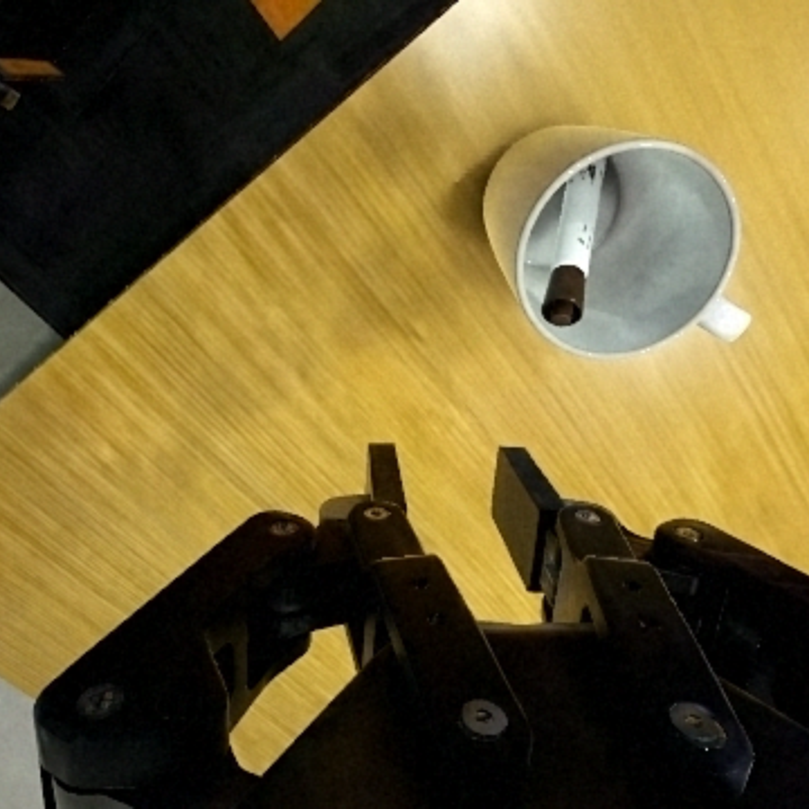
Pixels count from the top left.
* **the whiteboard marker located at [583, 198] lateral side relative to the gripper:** Right.
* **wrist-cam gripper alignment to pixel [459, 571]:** 6.4 centimeters to the right and 21.4 centimeters down.
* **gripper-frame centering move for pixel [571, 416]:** 13.0 centimeters to the right and 7.5 centimeters down.
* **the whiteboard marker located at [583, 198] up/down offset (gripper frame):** 6.8 centimeters up.
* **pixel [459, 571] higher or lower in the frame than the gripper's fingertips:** Lower.
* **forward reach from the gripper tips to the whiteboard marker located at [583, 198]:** 16.6 centimeters.
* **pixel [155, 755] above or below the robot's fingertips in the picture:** Below.
